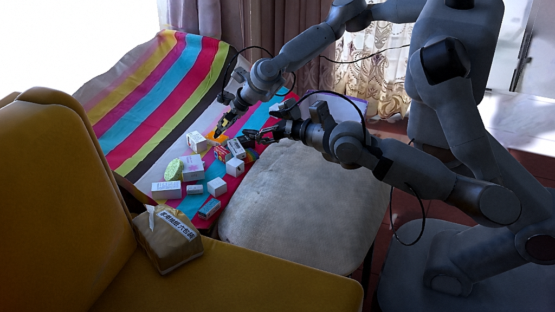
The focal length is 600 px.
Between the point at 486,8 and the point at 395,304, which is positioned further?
the point at 395,304

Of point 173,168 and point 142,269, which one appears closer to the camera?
point 142,269

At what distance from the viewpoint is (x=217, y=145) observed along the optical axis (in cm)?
201.8

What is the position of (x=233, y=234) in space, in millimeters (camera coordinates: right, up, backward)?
(-123, -221, -1703)

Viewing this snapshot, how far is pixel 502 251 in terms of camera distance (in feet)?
5.866

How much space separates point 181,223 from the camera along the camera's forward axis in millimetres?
1581

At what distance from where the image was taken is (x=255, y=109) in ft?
7.268

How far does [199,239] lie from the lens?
1.568 metres

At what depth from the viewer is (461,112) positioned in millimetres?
1347

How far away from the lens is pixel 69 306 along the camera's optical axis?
135.7 centimetres

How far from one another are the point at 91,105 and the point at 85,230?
0.759 metres

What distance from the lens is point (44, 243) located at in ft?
4.160

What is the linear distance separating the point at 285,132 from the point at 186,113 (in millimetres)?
828

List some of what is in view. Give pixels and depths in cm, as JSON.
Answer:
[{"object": "large white box", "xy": [195, 165], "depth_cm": 186.1}, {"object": "green round sponge", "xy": [169, 176], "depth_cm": 184.9}, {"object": "small white box", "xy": [217, 187], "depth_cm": 179.7}]

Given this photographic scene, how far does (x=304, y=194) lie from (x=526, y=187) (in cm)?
62.0

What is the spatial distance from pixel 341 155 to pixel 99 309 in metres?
0.682

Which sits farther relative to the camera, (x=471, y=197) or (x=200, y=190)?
(x=200, y=190)

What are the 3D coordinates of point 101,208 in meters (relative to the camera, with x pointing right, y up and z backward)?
(-0.420, -0.126, -1.443)
